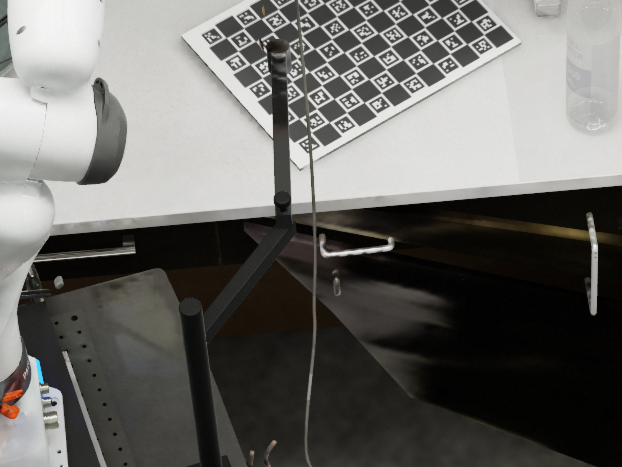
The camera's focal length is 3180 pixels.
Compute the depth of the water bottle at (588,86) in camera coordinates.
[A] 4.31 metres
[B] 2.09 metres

[A] 4.31 metres

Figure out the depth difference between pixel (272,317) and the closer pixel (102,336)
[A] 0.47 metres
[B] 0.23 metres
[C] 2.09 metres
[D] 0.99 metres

[D] 0.99 metres

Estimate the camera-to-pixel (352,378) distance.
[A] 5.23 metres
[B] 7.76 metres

[A] 5.23 metres

